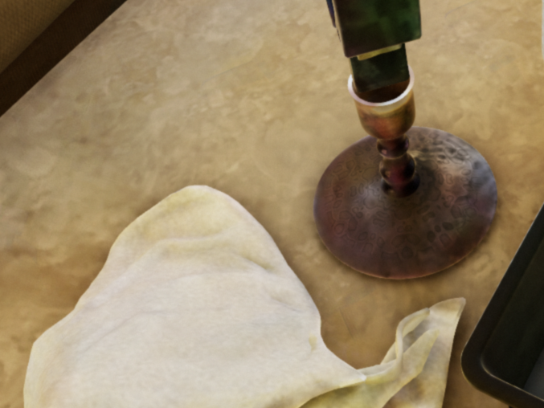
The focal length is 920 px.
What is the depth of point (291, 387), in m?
0.36
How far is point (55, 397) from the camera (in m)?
0.34
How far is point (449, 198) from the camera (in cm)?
45.7
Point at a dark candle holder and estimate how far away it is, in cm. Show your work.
Location: (436, 209)
Edge pixels: (338, 154), (497, 201)
Span in the image = √((497 - 338)² + (201 - 154)²) = 166 px
Real span ≈ 8.9 cm
Distance from the camera = focal length × real span / span in the image = 920 × 8.9 / 166 = 49.3 cm
